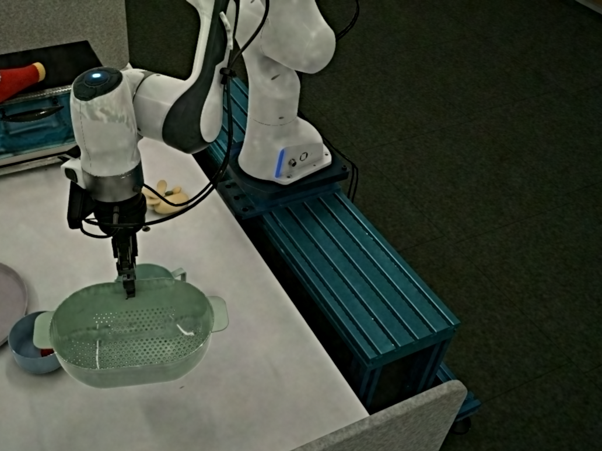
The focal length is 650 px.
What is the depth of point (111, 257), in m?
1.448
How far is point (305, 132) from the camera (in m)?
1.496
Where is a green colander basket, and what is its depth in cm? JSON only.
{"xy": [46, 336], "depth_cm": 103.4}
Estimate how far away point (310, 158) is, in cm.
154.0
